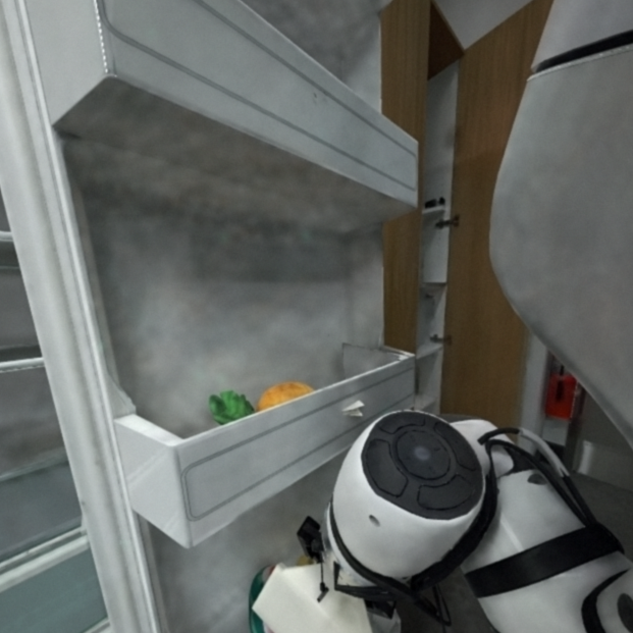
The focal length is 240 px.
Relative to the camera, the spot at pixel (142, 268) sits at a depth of 30.6 centimeters.
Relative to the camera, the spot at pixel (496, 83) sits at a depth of 123.4 centimeters.
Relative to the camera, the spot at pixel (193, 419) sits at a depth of 33.2 centimeters.
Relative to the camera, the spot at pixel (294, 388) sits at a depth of 28.3 centimeters.
